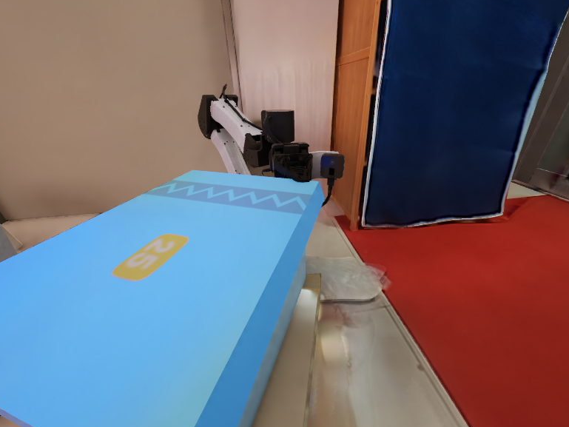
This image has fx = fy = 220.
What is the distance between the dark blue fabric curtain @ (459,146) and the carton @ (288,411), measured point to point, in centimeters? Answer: 75.9 centimetres
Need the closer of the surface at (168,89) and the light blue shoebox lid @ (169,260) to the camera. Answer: The light blue shoebox lid @ (169,260)
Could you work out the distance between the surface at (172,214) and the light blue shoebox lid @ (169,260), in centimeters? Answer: 8.5 centimetres
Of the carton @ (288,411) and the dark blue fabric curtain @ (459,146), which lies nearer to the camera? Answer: The carton
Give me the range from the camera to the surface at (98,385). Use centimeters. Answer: 11.6 centimetres
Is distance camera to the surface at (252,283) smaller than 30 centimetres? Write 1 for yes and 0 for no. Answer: 1
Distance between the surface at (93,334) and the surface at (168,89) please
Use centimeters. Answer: 81.5 centimetres
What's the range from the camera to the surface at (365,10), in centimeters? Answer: 53.6 centimetres
